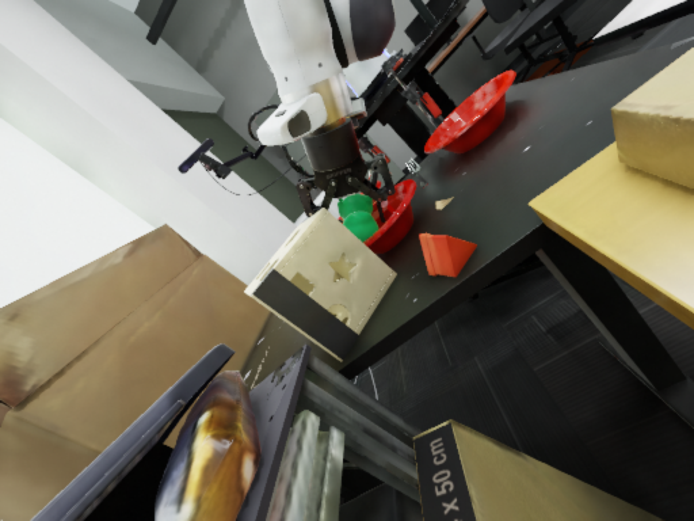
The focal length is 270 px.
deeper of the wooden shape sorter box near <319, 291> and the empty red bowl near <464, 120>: empty red bowl
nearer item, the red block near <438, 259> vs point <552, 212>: point <552, 212>
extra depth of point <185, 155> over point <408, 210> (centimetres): 135
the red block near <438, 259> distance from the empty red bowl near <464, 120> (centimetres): 40
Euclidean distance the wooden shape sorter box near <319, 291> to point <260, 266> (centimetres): 151
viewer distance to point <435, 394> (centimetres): 110
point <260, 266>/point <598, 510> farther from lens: point <260, 266>
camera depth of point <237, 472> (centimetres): 16
